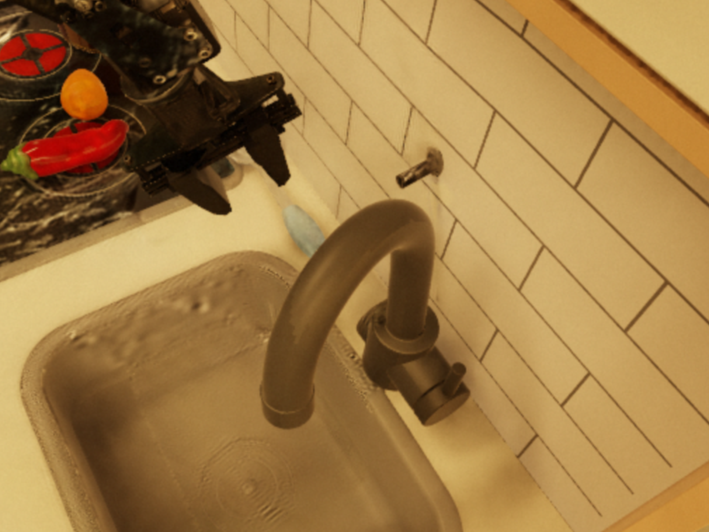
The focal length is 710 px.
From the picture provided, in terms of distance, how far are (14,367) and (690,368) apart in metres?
0.35

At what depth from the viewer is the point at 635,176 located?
0.25 m

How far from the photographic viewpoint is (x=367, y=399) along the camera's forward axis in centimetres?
42.0

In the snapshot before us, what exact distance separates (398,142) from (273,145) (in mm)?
69

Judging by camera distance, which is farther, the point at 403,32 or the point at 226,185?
the point at 226,185

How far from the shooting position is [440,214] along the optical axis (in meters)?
0.38

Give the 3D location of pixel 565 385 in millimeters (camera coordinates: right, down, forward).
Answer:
(100, 57, 343)

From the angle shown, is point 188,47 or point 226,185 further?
point 226,185

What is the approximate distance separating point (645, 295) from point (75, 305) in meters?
0.33

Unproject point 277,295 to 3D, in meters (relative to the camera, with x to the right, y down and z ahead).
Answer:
(-0.052, 0.020, 0.479)

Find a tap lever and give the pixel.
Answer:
(444, 400)

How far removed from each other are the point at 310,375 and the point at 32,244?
0.27 meters

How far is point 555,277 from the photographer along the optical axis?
12.44 inches

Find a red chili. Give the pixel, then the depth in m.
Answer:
(23,159), 0.468 m

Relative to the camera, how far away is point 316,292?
26.5cm

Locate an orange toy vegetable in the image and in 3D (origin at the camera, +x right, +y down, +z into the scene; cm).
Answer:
(87, 104), at (-19.0, -11.5, 50.1)

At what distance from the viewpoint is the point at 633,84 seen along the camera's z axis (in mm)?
161

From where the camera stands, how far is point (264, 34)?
0.48 metres

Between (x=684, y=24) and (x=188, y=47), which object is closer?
(x=684, y=24)

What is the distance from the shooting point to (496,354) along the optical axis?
0.39m
